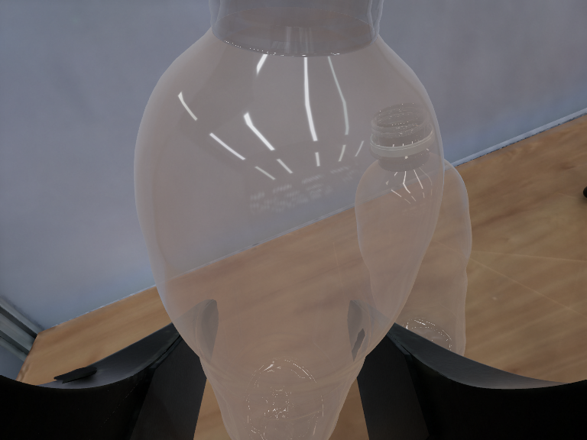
Question: Looking at this photo, what's the depth of the spot at column 38, row 94? Give it in cm. Answer in JSON.
Answer: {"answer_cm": 32.7}

Question: Of the clear bottle at pixel column 322, row 131 and the spot at column 572, row 130, which has the smaller depth? Answer in JSON.
Answer: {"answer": "clear bottle at pixel column 322, row 131"}

Question: what depth is the spot at column 467, row 182 at
Give it in cm. Answer in JSON.
Answer: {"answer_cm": 42.7}

